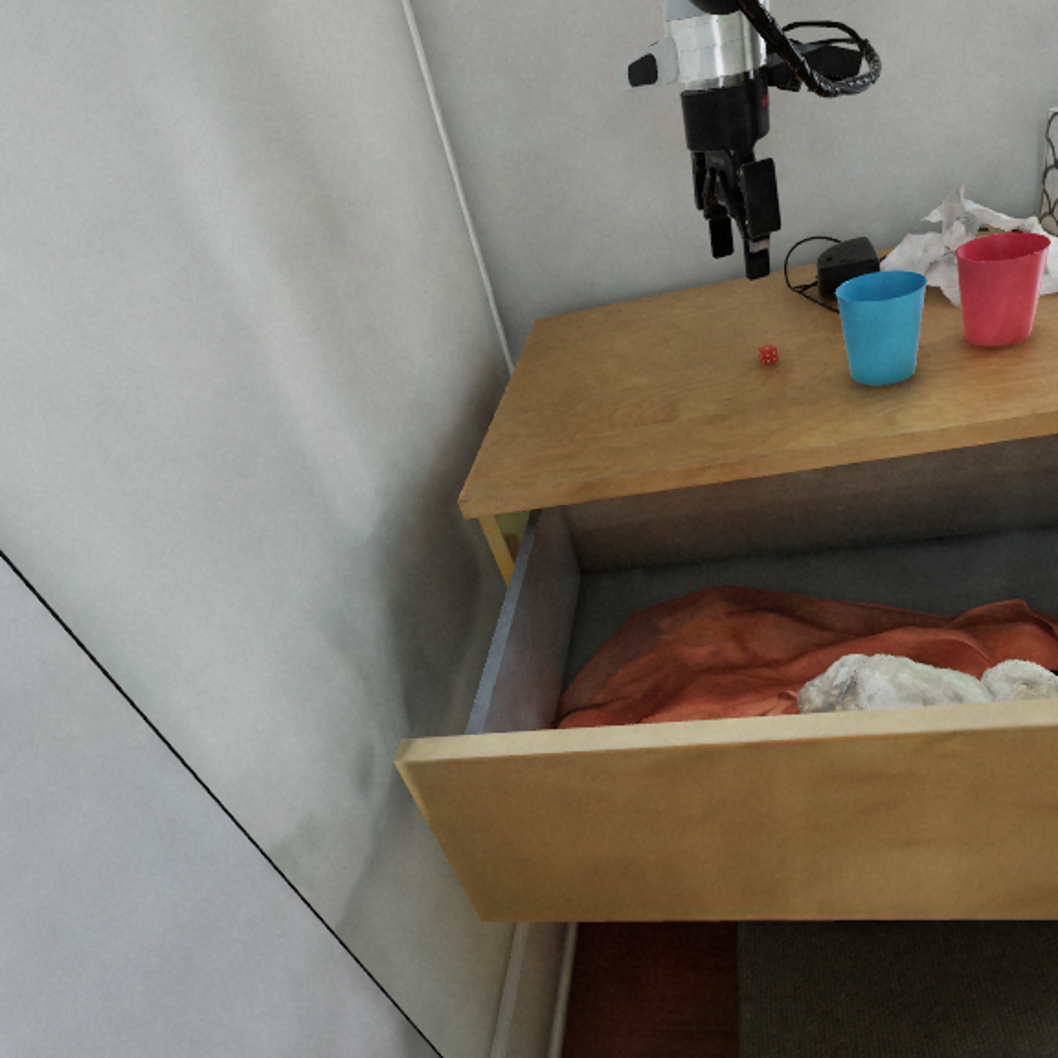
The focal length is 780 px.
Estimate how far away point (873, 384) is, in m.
0.717
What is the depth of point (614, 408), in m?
0.811
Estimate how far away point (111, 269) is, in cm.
46.8
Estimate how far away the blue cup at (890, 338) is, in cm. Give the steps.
Actual span ≈ 10.5 cm
Opposite edges: (878, 272), (898, 382)
Span in pixels = sqrt((898 - 878)^2 + (382 - 272)^2) = 112 px
Distance = focal length * actual span / span in pixels = 780 * 10.5 / 112 = 73.1 cm
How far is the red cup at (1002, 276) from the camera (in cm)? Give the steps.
Actual span ≈ 10.6 cm
Opposite edges: (1002, 233), (1002, 344)
Span in pixels = 344 - 233 = 111 px
Distance = focal length * actual span / span in pixels = 780 * 10.6 / 111 = 74.5 cm
